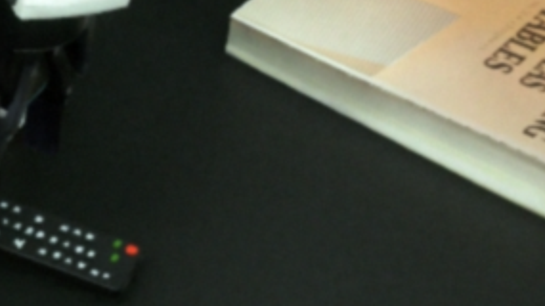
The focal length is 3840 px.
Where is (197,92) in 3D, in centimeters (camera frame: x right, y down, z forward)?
(-4.6, -3.7, 238.3)

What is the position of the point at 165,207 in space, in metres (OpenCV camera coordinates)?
(-0.064, 0.032, 2.288)

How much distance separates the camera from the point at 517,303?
7.379 ft

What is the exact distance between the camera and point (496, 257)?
2.282 meters

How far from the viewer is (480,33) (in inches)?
94.16

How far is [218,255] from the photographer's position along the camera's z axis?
2257 mm

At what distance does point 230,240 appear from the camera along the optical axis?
89.34 inches

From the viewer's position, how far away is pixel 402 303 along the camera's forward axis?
223.8 cm

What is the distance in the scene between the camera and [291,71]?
7.824 feet

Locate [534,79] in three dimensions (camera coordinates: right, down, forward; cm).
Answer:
(16.0, -4.5, 235.8)

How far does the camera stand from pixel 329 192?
91.18 inches

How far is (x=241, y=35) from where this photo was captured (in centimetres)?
239.3
